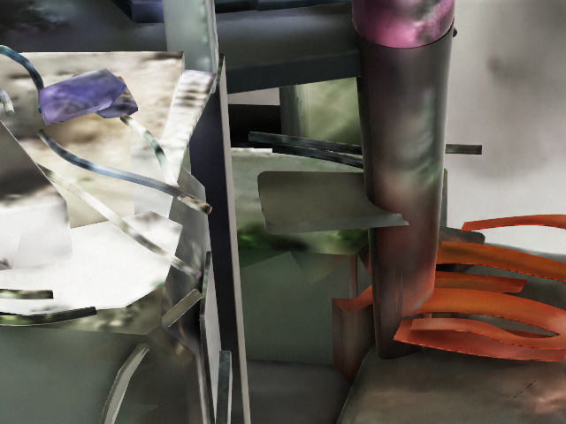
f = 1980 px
Am I right that the spot at (403, 318) is closer to the camera than the spot at (6, 313), or not? -> Nope.
Am I right that the spot at (197, 329) is closer to the camera than the spot at (428, 108), or not? -> Yep.
Please tell me the depth of the dark cylinder at pixel (406, 187) as seen from the camera. Measure in metres. -> 1.51 m.
Tell me the distance from the camera to the spot at (463, 254). Measure in metres. -> The camera is 1.66 m from the spot at (463, 254).
What's the depth to the spot at (406, 269) (metres)? -> Roughly 1.57 m.
